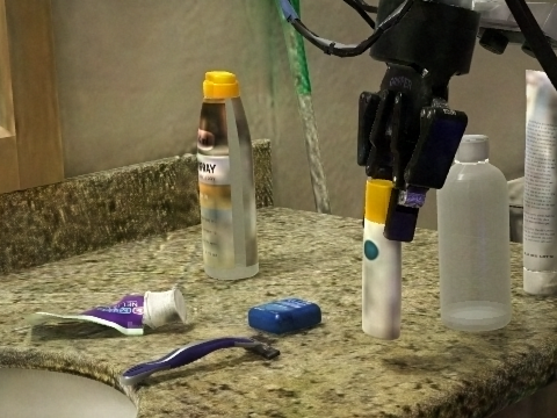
Operator: From the camera, how far is the small bottle @ (382, 276)? Tell me briefly.
Robot: 0.98 m from the camera.
Operator: Depth estimate for the blue dental floss box @ (297, 311), please. Tell me briefly.
Robot: Close to 1.11 m.
Operator: I need the actual distance from the spray bottle @ (223, 135) to the blue dental floss box @ (297, 311), not the on-screen one. Tell me briefly.
Robot: Looks like 0.22 m.
Operator: How far away does the spot at (540, 308) sit from the point where this was shot? Answer in a sentence.
Robot: Its depth is about 1.15 m.
Operator: distance camera the purple razor @ (140, 370)
Tell me briefly.
Robot: Around 0.99 m.
Operator: Which is the more faraway one, the spray bottle @ (223, 135) or the translucent bottle @ (469, 240)? Answer in a sentence.
Robot: The more distant is the spray bottle.
Operator: Under 0.5 m from the camera, the spot at (102, 376)? (Y/N)
Robot: N
Operator: Does the spot at (86, 26) lie beyond 0.58 m of the camera? (Y/N)
Robot: Y
